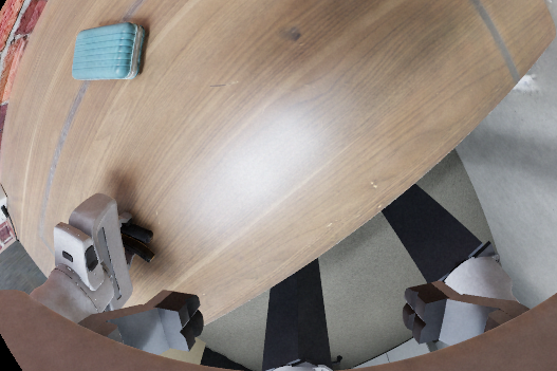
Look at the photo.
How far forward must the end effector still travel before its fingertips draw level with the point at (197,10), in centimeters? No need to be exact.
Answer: Roughly 15 cm ahead of the tips.
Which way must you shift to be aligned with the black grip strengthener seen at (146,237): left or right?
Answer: I'm going with left.
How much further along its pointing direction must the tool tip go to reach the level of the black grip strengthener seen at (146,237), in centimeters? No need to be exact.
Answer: Still 24 cm.
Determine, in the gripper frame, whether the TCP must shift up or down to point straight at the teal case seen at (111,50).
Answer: You'd move up.
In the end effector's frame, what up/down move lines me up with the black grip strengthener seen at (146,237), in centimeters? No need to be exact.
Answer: It's 4 cm down.
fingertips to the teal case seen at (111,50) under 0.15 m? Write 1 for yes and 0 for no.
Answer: 0
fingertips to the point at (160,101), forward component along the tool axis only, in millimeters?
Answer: 195 mm more.
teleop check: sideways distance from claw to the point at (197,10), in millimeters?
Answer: I'd say 138 mm left.
